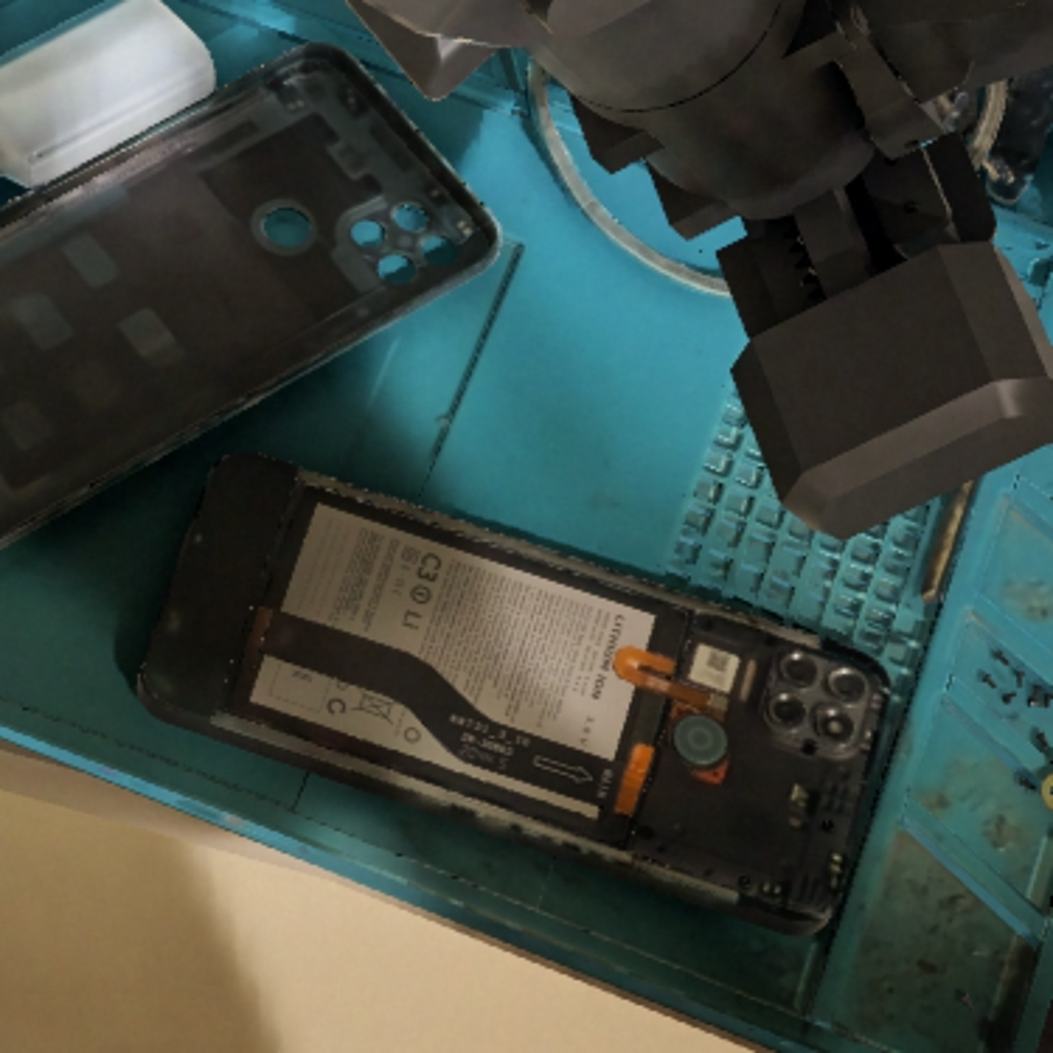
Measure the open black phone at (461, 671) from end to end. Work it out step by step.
True size ≈ 16.7 cm
Opposite edges: (171, 575), (861, 805)
Apparent size = sqrt((861 - 171)^2 + (805 - 575)^2) = 727 px
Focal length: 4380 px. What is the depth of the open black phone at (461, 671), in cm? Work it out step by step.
Depth = focal length * true size / apparent size = 4380 * 16.7 / 727 = 100.6 cm
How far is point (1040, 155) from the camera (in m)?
1.102
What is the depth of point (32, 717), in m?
1.011
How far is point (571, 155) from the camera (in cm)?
110.1
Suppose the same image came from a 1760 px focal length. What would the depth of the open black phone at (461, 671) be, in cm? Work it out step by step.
Depth = focal length * true size / apparent size = 1760 * 16.7 / 727 = 40.4 cm
